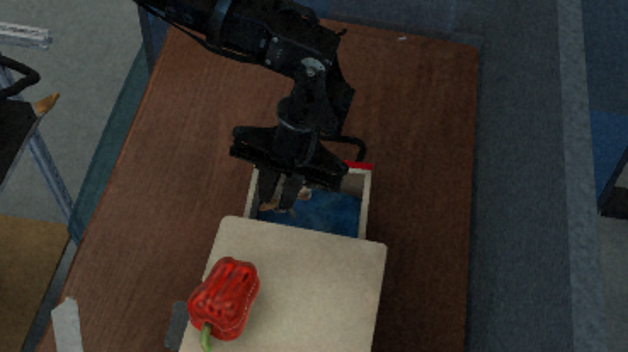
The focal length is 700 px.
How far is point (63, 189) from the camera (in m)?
1.20
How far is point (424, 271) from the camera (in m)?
0.74
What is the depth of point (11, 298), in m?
1.22
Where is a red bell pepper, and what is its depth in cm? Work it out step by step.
Position in the image: (206, 310)
Endpoints: (200, 333), (254, 265)
Apparent size = √((254 − 200)² + (333 − 265)²) = 87 px
True size ≈ 6.7 cm
Distance = focal length × true size / apparent size = 700 × 6.7 / 87 = 53.9 cm
